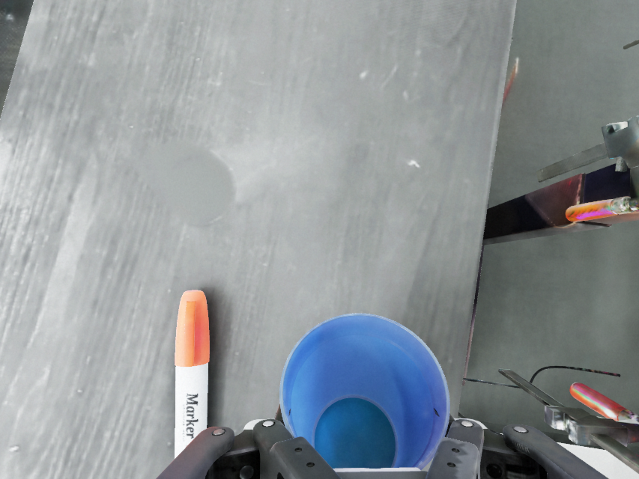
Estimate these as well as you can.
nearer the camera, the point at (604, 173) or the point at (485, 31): The point at (485, 31)
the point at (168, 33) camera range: 11 in
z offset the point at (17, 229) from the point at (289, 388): 4 in
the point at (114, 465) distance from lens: 9 in
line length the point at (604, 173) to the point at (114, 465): 26 in
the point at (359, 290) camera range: 10 in
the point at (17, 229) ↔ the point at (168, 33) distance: 8 in
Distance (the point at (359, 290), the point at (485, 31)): 9 in
